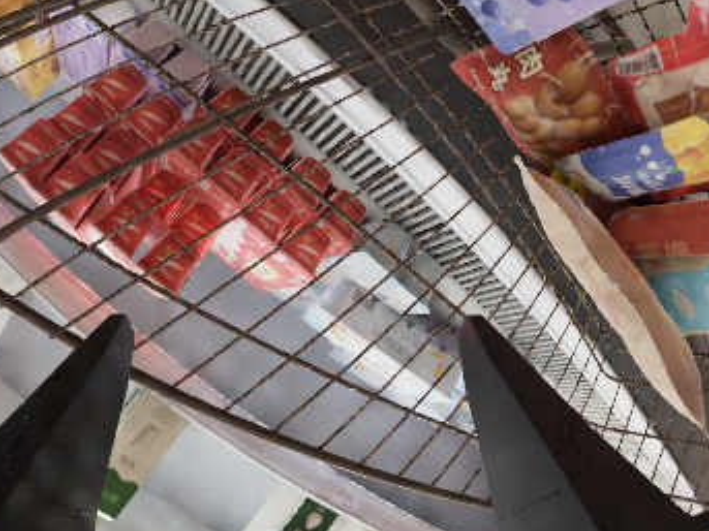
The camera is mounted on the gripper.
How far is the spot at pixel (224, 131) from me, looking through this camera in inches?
Roughly 19.5 inches from the viewpoint.

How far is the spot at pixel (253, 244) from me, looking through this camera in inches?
Roughly 22.2 inches from the viewpoint.

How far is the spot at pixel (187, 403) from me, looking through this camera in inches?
Roughly 9.6 inches from the viewpoint.

